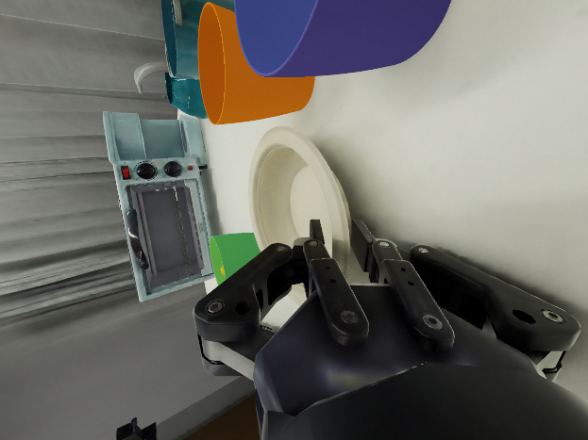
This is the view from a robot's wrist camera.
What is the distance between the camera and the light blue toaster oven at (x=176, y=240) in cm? ~53.9 centimetres
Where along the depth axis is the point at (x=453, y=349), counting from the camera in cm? ~7.2 centimetres
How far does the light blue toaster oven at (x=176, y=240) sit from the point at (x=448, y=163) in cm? ~56.5 centimetres
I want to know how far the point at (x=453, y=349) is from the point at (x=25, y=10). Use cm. ~114.1 centimetres
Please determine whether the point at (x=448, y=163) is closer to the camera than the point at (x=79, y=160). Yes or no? Yes
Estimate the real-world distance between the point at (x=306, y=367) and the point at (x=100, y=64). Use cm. ~121.6 centimetres
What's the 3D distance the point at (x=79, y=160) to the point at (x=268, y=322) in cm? ~162.5 centimetres
